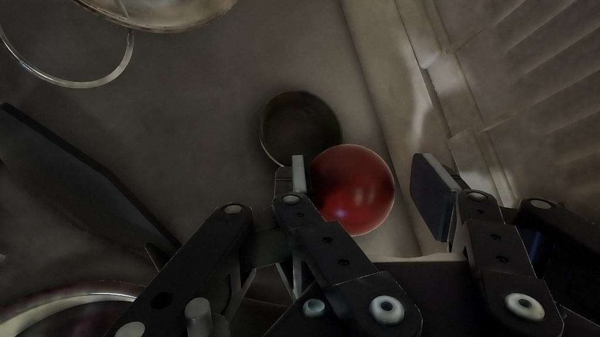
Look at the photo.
Query: Is the closest approach of the TCP's axis to the spot at pixel (228, 85) within 3 centimeters?
Result: No.
Query: Is the closest approach of the TCP's axis to the spot at pixel (377, 37) within 2.4 centimeters?
Result: No.
Query: Is the closest approach of the TCP's axis to the spot at pixel (389, 215) within 1.4 centimeters?
Result: No.
Query: Would the gripper still be short of the spot at pixel (377, 37) after advancing 10 centimeters in the direction it points?
Result: No.
Query: How far forward is the spot at pixel (389, 215), measured from the fingertips along where the gripper points?
Result: 0.8 centimeters.
Query: From the camera, how far is the spot at pixel (228, 85)?
Result: 18.1 centimeters.
